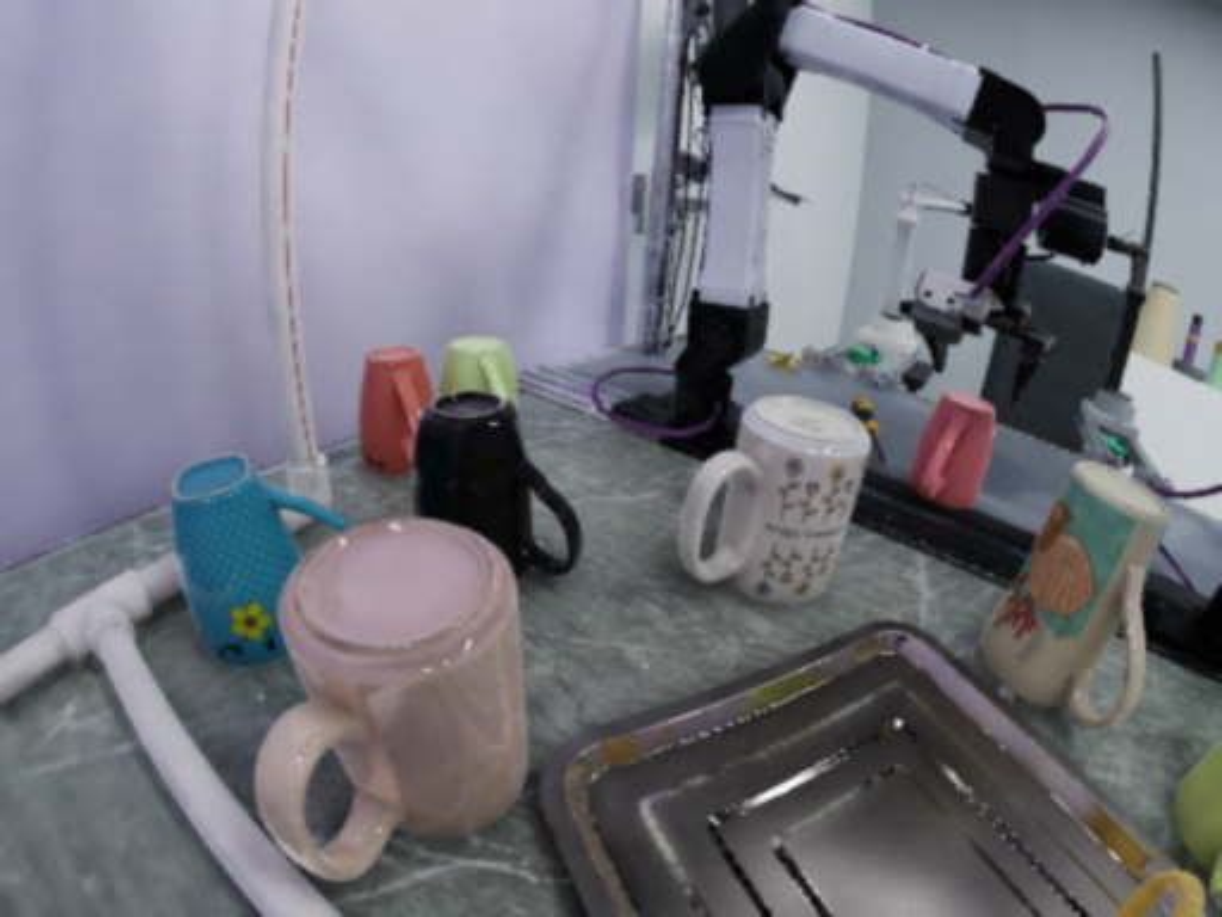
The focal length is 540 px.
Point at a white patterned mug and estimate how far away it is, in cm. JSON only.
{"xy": [810, 476], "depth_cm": 29.8}
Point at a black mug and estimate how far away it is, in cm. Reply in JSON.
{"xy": [468, 447], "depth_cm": 29.7}
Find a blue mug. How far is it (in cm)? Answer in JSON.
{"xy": [235, 552], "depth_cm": 22.6}
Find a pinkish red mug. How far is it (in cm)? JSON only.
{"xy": [960, 426], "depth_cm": 43.5}
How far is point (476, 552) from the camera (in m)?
0.185
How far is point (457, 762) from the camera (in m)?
0.161
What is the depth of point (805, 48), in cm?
35.4
